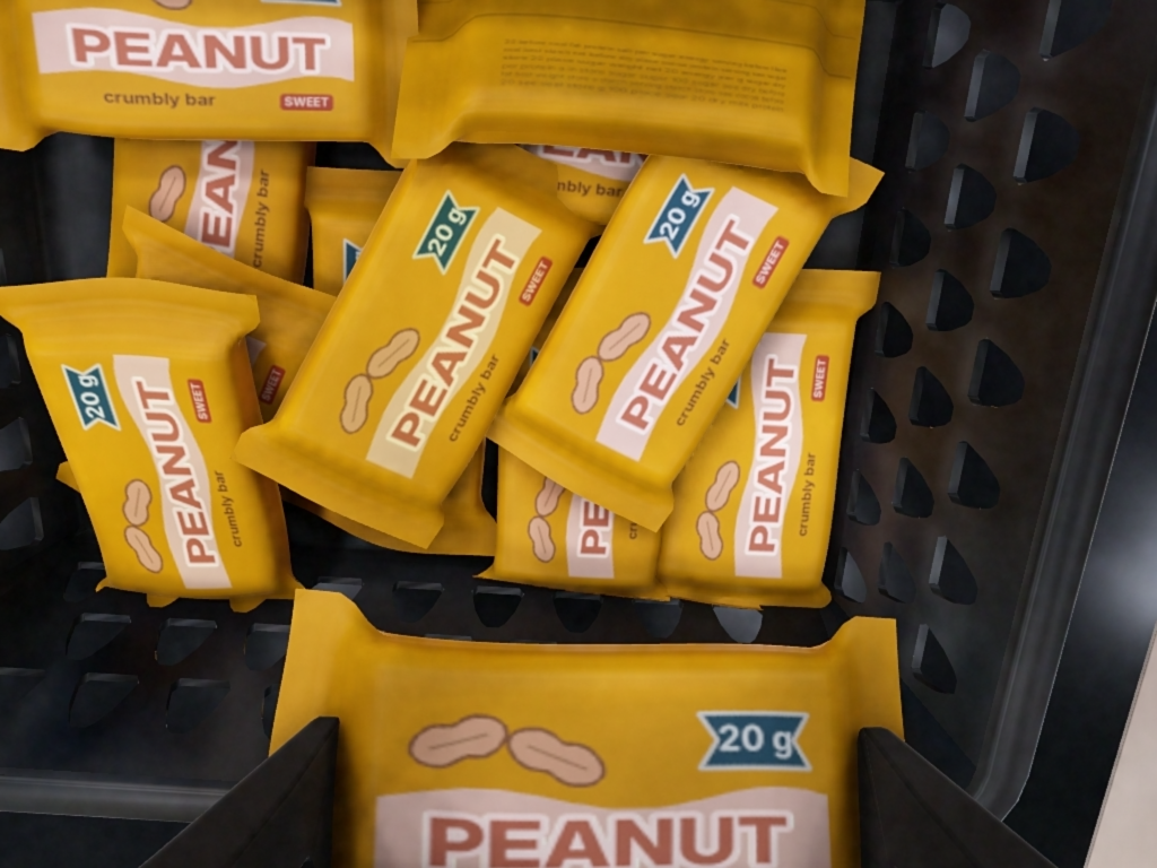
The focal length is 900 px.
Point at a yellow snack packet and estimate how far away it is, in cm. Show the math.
Location: (616, 446)
Endpoints: (594, 248), (754, 349)
Span in the image = sqrt((754 - 594)**2 + (349 - 248)**2) = 189 px
True span ~ 3.3 cm
Distance from the camera = focal length * true span / span in the image = 900 * 3.3 / 189 = 15.7 cm
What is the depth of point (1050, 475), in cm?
12.4
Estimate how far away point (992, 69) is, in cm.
16.5
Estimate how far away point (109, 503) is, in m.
0.16
